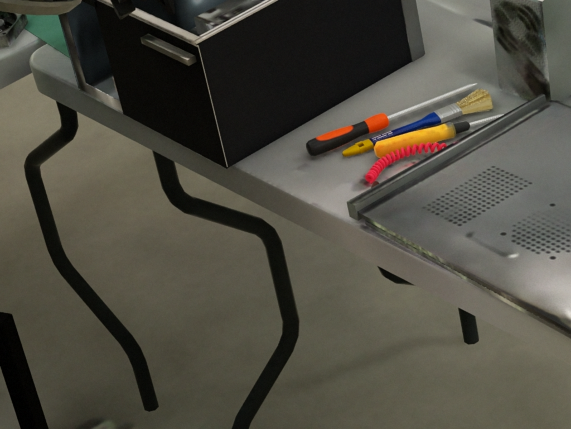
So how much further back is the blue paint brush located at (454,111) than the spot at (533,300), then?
0.36m
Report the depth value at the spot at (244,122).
2.59m
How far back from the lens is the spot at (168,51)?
2.54m
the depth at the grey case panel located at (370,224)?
2.42m
